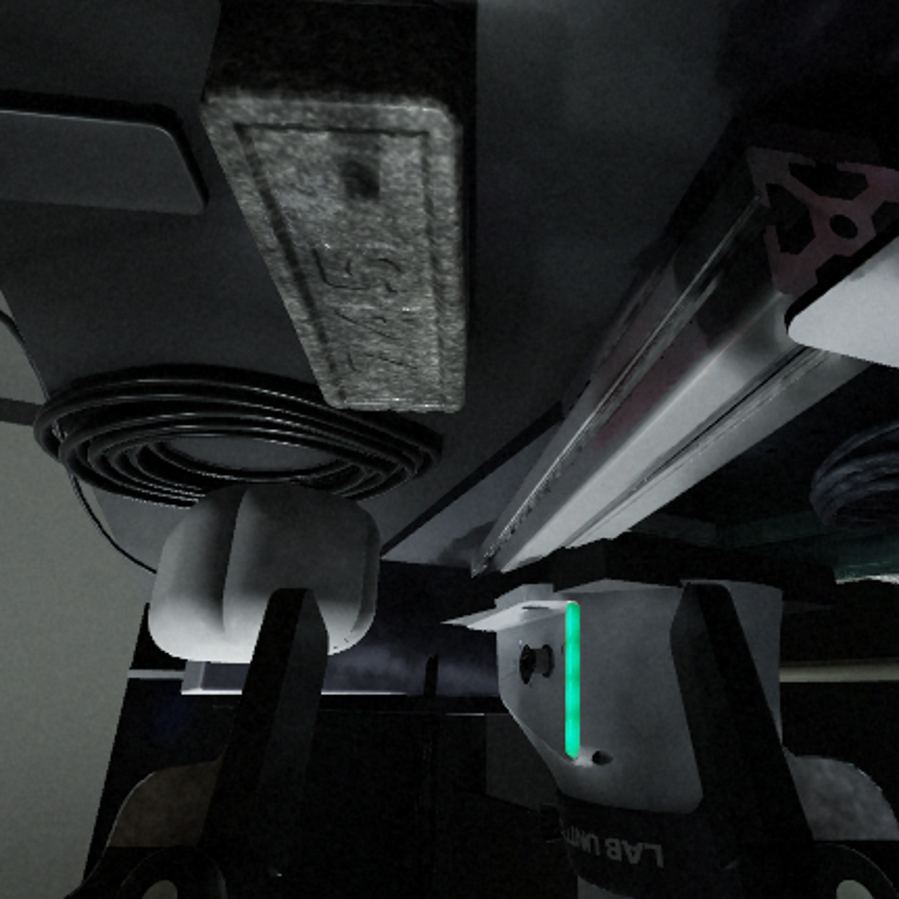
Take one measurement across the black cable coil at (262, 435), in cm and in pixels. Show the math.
True size: about 19.5 cm
Endpoints: (39, 444), (423, 430)
Apparent size = sqrt((423 - 39)^2 + (444 - 430)^2) = 384 px
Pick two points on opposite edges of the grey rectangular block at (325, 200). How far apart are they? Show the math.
True size: about 5.0 cm
Endpoints: (235, 200), (468, 200)
Apparent size = 468 - 235 = 233 px
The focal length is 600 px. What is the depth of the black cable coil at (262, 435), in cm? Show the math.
Distance from the camera = focal length * true size / apparent size = 600 * 19.5 / 384 = 30.5 cm
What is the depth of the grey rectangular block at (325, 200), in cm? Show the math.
Distance from the camera = focal length * true size / apparent size = 600 * 5.0 / 233 = 12.9 cm
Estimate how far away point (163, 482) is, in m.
0.34
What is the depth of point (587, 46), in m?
0.12
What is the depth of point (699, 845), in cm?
26.7
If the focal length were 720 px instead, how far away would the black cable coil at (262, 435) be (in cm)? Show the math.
Distance from the camera = focal length * true size / apparent size = 720 * 19.5 / 384 = 36.6 cm
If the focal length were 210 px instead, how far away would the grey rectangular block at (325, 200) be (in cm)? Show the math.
Distance from the camera = focal length * true size / apparent size = 210 * 5.0 / 233 = 4.5 cm
